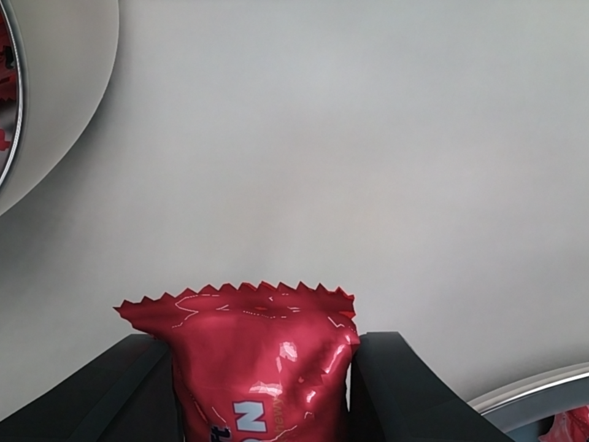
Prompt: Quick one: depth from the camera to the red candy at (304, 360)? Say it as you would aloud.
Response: one hundred millimetres

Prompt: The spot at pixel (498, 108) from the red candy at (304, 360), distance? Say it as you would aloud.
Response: one hundred nineteen millimetres

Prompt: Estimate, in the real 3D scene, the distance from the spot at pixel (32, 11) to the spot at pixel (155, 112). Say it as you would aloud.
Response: seventy-five millimetres

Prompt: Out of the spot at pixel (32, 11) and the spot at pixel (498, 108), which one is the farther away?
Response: the spot at pixel (498, 108)

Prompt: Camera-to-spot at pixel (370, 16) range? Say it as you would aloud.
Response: one hundred ninety-three millimetres

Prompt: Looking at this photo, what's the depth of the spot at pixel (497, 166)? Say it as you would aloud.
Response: two hundred seven millimetres

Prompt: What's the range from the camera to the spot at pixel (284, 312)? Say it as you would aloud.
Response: one hundred one millimetres

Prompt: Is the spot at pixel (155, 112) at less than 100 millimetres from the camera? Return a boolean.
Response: false

